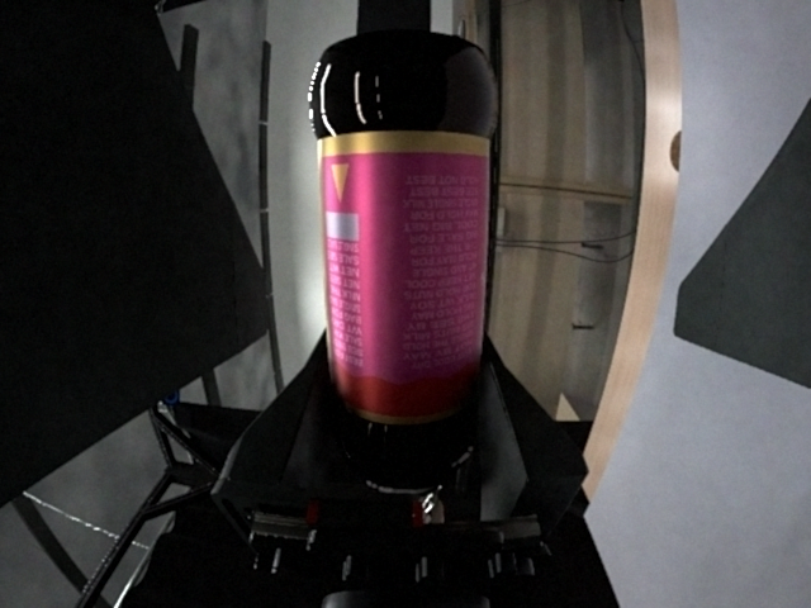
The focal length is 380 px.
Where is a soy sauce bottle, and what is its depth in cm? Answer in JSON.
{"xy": [402, 227], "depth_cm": 10.8}
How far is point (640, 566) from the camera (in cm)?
32.9
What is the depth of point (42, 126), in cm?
1.9
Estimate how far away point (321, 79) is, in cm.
10.1
